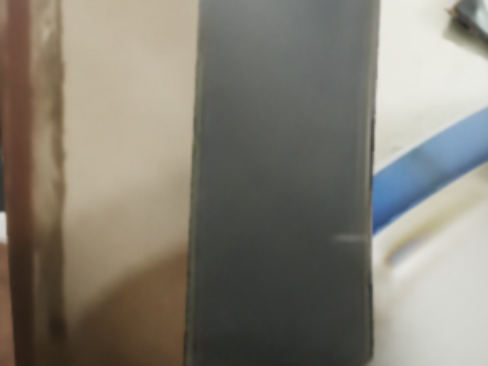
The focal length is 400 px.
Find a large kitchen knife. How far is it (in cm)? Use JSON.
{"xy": [282, 109], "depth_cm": 6.7}
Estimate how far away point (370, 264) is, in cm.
6.7
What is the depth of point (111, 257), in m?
0.115
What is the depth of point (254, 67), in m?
0.067
